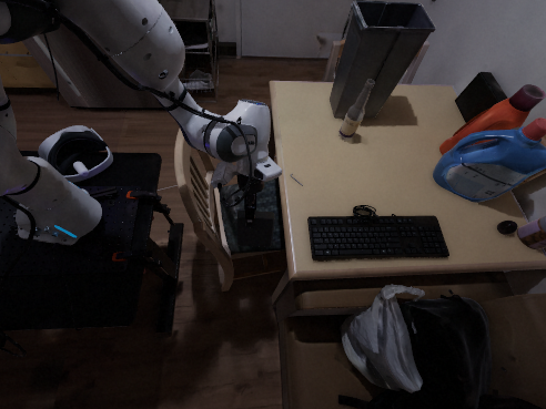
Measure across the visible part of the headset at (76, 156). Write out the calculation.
True size ≈ 19.2 cm
Edge pixels: (63, 129), (87, 178)
Size in the image = √((87 − 63)² + (178 − 129)²) = 55 px
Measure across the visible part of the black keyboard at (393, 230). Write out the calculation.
True size ≈ 45.0 cm
Edge pixels: (309, 233), (441, 229)
Size in the image = √((441 − 309)² + (233 − 229)²) = 132 px
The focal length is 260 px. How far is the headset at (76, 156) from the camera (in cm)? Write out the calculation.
Distance from the camera = focal length × true size ÷ size in the image = 260 × 19.2 ÷ 55 = 90.8 cm
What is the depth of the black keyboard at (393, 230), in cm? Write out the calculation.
Distance from the camera = focal length × true size ÷ size in the image = 260 × 45.0 ÷ 132 = 88.6 cm
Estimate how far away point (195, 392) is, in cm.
127.3
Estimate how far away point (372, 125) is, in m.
1.083
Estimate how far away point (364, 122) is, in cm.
108.8
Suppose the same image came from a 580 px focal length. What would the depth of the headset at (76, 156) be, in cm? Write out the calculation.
Distance from the camera = focal length × true size ÷ size in the image = 580 × 19.2 ÷ 55 = 202.5 cm
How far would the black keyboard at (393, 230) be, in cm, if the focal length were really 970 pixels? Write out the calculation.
Distance from the camera = focal length × true size ÷ size in the image = 970 × 45.0 ÷ 132 = 330.7 cm
